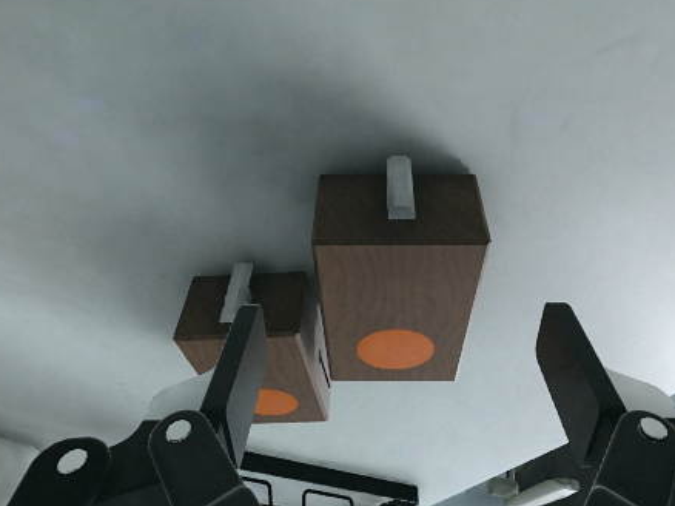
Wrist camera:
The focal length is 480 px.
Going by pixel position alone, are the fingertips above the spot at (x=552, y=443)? yes
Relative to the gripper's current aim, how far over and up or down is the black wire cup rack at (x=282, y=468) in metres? left by 0.078 meters; down by 0.246 meters
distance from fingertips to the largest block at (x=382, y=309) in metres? 0.020 meters
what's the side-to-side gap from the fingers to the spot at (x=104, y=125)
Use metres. left by 0.097 meters
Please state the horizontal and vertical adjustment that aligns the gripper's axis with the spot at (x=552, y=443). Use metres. right by 0.122 meters; down by 0.219 meters
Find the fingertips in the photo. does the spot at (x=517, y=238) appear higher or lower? higher
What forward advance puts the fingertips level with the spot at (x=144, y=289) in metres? 0.056 meters
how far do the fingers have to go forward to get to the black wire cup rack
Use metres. 0.103 meters
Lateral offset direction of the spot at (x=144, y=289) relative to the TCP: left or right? left
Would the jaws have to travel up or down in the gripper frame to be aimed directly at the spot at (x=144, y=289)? down
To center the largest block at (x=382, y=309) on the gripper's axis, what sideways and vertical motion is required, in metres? left by 0.005 meters; down by 0.014 meters
